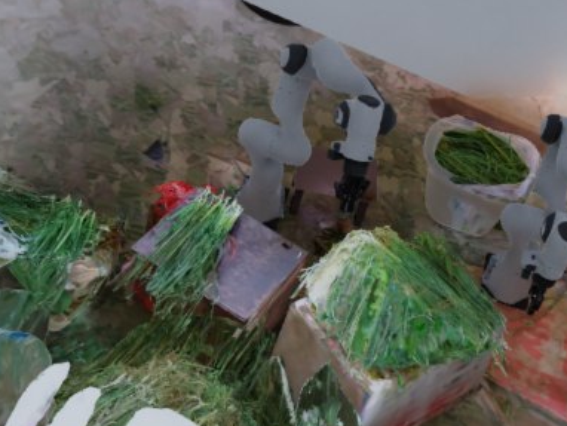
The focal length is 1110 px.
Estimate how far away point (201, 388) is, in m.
3.127
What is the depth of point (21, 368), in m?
2.858
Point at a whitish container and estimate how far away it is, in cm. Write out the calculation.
Position in the image: (456, 196)
Edges: (426, 161), (528, 197)
Apparent size = √((528 − 426)² + (197 − 161)²) = 108 px
True size ≈ 38.0 cm
Distance from the camera = focal length × true size / apparent size = 1110 × 38.0 / 108 = 390.6 cm
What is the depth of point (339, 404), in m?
3.137
